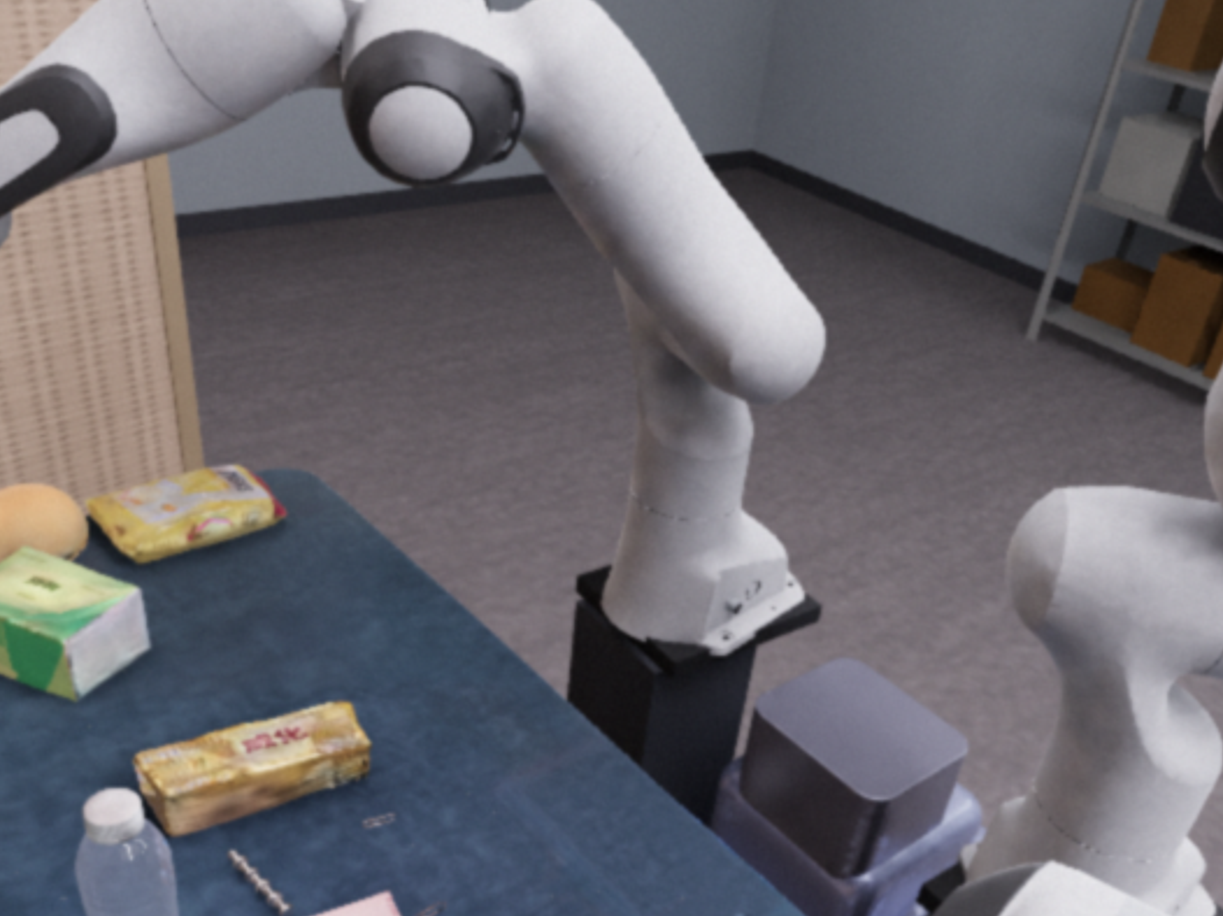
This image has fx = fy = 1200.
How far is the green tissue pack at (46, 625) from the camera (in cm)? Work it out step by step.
Actual size ≈ 11.6 cm
Edges: (25, 683), (70, 562)
Size in pixels = √((70 − 25)² + (683 − 562)²) = 129 px
Depth = focal length × actual size ÷ size in pixels = 1200 × 11.6 ÷ 129 = 107.9 cm
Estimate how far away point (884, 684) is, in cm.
119.6
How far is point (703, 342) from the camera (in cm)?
98.4
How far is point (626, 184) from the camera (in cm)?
90.1
